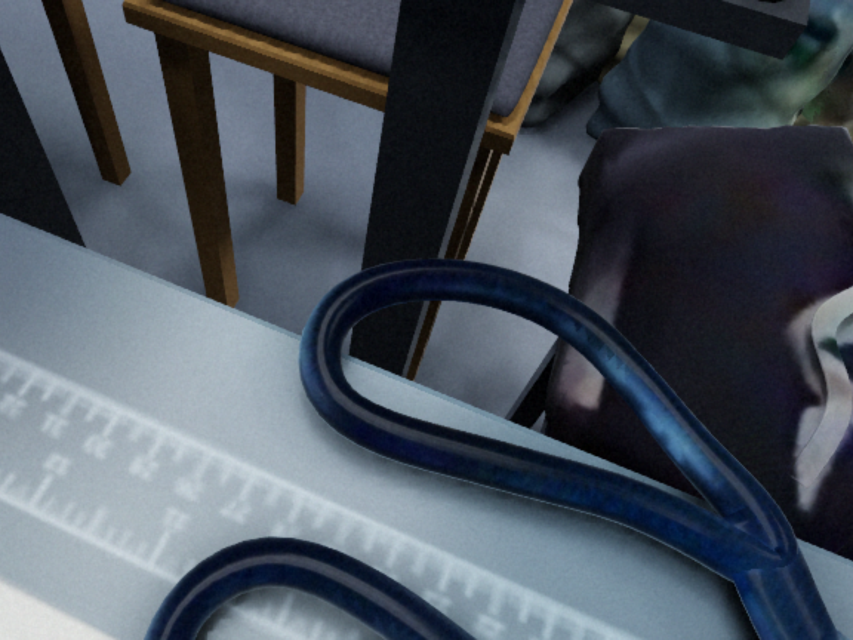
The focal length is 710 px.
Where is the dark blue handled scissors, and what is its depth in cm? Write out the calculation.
Location: (751, 544)
Endpoints: (320, 300), (792, 527)
Apparent size = √((792 − 320)² + (527 − 300)²) = 524 px
Real size ≈ 9.4 cm
Depth = focal length × real size / apparent size = 710 × 9.4 / 524 = 12.7 cm
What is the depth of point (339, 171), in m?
1.114
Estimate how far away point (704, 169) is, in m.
0.528
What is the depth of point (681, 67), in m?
1.000
